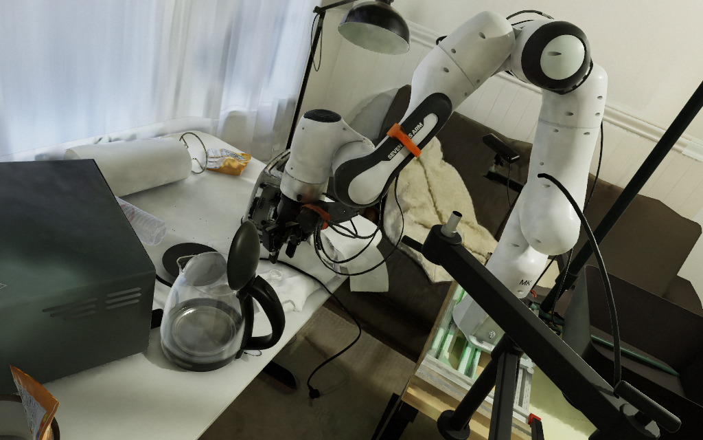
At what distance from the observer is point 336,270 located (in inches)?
44.50

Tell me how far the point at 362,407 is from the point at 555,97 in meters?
1.37

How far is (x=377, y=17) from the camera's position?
1.10 metres

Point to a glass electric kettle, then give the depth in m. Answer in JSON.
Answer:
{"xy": [208, 320], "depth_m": 0.724}

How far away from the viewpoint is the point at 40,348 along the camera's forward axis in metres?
0.63

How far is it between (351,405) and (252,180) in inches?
37.74

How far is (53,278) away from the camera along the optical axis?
0.61 m

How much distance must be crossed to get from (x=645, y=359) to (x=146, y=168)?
1437mm

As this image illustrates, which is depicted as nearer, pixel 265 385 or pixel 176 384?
pixel 176 384

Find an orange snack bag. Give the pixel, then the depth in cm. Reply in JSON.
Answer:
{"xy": [37, 412], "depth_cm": 53.8}

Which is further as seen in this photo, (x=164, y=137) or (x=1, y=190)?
(x=164, y=137)

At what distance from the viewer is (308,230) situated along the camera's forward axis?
845 mm

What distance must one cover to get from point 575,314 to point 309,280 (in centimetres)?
70.4

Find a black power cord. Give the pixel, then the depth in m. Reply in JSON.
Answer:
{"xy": [312, 392], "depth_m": 1.246}

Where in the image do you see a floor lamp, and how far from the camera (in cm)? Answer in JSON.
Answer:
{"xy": [377, 29], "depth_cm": 127.3}

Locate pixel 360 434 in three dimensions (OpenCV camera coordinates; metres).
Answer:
(0.032, 0.792, 1.635)

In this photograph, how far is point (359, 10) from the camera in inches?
44.18

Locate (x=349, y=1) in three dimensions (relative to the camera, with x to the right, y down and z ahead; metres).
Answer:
(-0.006, -0.711, 1.441)

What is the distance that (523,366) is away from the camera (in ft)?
3.32

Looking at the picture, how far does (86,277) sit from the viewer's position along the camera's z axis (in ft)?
2.06

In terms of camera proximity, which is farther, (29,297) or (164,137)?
(164,137)
